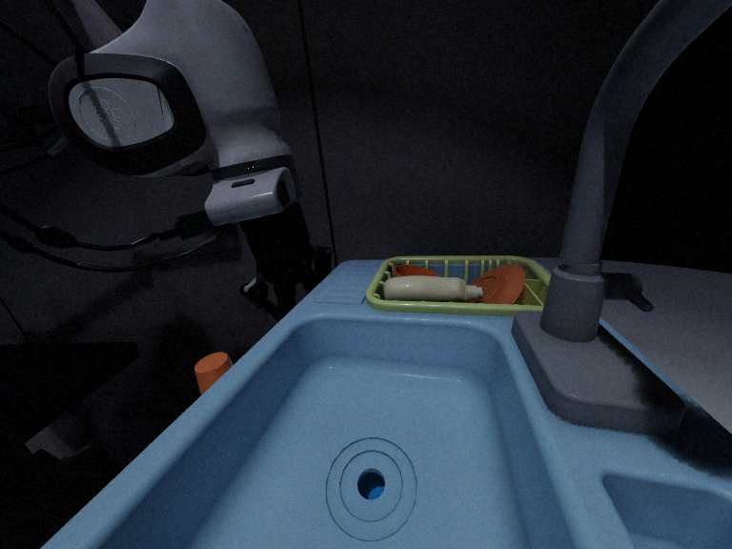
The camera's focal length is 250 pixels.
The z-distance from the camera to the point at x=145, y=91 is 19.9 centimetres.
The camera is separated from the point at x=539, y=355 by 14.1 centimetres.
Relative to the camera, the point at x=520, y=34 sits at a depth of 72.0 centimetres.
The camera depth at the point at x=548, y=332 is 15.8 centimetres.
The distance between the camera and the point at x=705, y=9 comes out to 7.5 centimetres.
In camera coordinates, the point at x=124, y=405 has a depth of 111.5 centimetres.
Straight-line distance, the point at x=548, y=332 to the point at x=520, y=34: 96.6 centimetres.
